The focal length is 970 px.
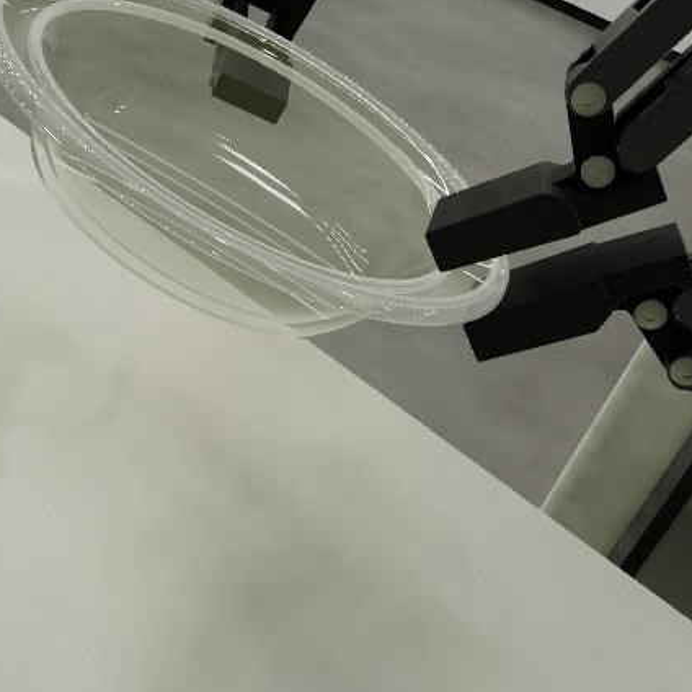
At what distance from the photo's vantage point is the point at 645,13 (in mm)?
125

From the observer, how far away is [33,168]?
0.52m

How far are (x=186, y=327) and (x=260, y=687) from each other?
18.9 cm

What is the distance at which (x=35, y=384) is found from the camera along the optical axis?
371 millimetres

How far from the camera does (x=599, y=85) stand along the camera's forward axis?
130 millimetres

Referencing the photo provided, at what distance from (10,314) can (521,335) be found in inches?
12.03

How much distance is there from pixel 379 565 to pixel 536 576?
6.9 centimetres

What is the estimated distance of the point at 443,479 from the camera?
42.5 centimetres

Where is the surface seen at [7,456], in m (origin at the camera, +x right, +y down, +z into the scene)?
(-0.118, 0.038, 0.335)

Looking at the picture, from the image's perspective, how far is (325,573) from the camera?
350mm

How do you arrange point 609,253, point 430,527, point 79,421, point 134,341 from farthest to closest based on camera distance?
point 134,341 > point 430,527 > point 79,421 > point 609,253

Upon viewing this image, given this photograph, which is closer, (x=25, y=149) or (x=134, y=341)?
(x=134, y=341)

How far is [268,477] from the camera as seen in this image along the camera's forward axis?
381mm

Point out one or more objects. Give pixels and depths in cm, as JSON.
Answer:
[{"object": "clear glass saucer", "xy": [208, 126], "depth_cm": 18.1}]

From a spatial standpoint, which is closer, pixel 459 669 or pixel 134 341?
pixel 459 669

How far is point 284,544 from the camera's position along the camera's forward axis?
35.4 centimetres

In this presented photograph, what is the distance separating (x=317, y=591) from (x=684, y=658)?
14.8 centimetres

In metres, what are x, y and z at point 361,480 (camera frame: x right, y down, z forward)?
(0.006, 0.054, 0.402)
